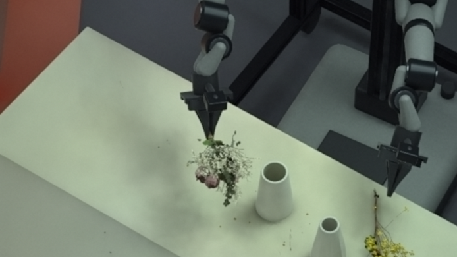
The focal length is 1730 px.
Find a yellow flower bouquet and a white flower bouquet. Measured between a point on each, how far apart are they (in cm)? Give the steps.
Yellow flower bouquet: at (369, 244), depth ≈ 350.6 cm
White flower bouquet: at (201, 174), depth ≈ 356.0 cm
Offset in the image plane ≈ 36.8 cm
Depth offset = 356.0 - 350.6 = 5.4 cm
Total distance = sqrt(offset in the image plane^2 + depth offset^2) = sqrt(36.8^2 + 5.4^2) = 37.2 cm
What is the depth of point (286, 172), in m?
3.581
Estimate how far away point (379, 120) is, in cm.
452.5
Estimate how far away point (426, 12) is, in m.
3.680
